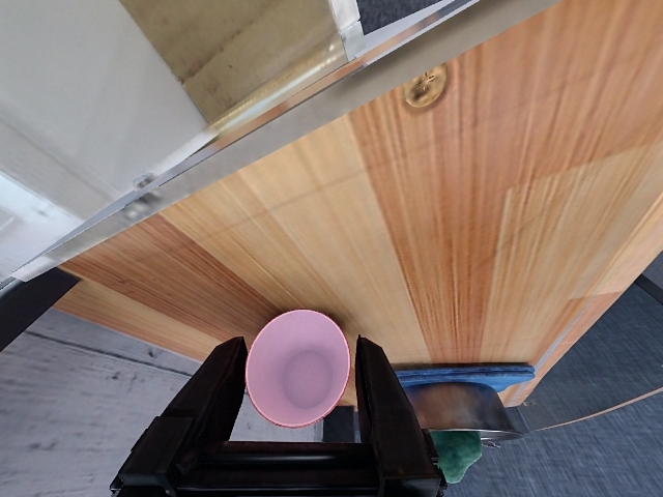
Which way and how far, horizontally and vertically, to line the fingers up with the silver metal pan located at [482, 400]?
Options: right by 117 mm, up by 59 mm | right by 117 mm, down by 59 mm | left by 117 mm, down by 59 mm | left by 117 mm, up by 59 mm
-> right by 117 mm, down by 59 mm
How far does the spot at pixel [425, 406] sit to either side of the jaws?
Options: right by 79 mm | left by 79 mm
-> right by 79 mm
From the wrist camera view, how far is the spot at pixel [392, 339] from the fingertips?
Options: 130 mm | 83 mm | 53 mm
-> 53 mm
